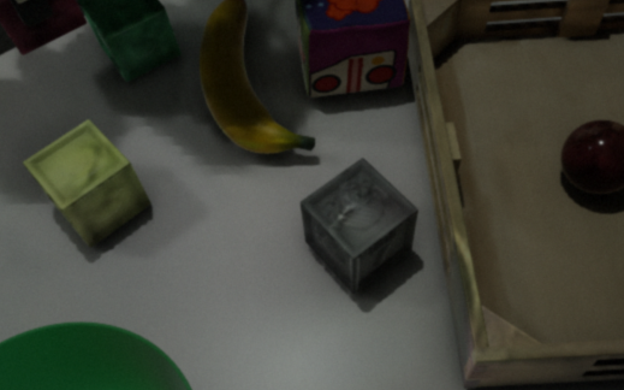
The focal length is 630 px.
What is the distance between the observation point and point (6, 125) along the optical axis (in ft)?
1.71

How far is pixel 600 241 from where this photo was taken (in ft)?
1.41

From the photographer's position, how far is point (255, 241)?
1.475ft

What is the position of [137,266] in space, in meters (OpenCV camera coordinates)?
(-0.123, 0.050, 0.444)

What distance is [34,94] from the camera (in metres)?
0.54

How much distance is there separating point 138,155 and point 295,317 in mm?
185

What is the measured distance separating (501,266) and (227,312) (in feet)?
0.61

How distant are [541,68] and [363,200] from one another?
0.22 m

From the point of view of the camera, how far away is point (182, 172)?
48.5 cm

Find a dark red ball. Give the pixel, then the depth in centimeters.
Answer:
(604, 163), 41.2 centimeters

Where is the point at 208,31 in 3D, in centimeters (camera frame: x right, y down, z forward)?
(-8.5, -13.3, 51.8)

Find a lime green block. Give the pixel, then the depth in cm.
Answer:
(95, 196), 42.7 cm

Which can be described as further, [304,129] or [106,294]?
[304,129]

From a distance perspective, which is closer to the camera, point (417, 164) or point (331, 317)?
point (331, 317)

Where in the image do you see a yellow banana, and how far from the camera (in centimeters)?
[245, 123], 46.8 centimeters

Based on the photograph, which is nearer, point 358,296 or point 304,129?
point 358,296

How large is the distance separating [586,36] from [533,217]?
0.19m

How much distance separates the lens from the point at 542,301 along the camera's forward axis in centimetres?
40.8

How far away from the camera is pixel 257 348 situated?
1.337 feet

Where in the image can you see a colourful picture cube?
(336, 37)

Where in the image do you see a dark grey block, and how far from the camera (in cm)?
[349,219], 39.5 cm

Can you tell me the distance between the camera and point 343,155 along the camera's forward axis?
48.5 centimetres
